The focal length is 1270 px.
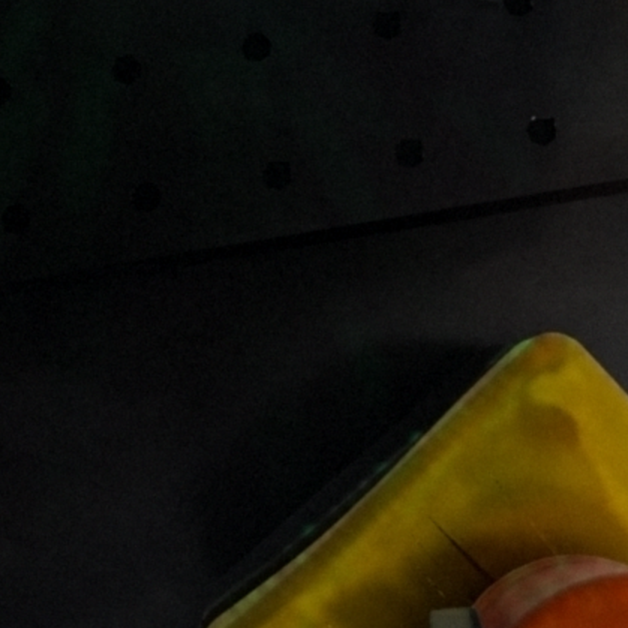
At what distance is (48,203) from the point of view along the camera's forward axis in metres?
0.243

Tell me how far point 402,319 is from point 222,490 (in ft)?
0.160

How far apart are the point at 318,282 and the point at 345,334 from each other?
1.2 cm

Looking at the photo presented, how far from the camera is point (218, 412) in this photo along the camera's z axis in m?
0.250

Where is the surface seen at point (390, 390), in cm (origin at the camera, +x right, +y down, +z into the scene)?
(1.5, 1.5, 24.9)

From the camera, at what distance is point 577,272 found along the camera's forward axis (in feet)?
0.816

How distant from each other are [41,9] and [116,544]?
0.346 ft

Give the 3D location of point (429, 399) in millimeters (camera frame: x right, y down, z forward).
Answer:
(21, 16, 232)

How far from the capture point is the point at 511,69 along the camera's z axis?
0.240 meters

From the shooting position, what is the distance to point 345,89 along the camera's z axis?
24.2 cm

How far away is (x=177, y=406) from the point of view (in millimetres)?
251

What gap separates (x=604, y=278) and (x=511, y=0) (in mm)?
57

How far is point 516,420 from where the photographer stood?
180 mm

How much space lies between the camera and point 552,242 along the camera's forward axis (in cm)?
25.0

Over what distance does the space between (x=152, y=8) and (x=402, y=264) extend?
6.9cm

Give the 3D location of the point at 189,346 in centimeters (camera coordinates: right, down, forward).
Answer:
(-2.5, 0.7, 25.2)

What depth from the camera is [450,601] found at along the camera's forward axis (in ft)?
0.577

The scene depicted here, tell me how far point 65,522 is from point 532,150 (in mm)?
116
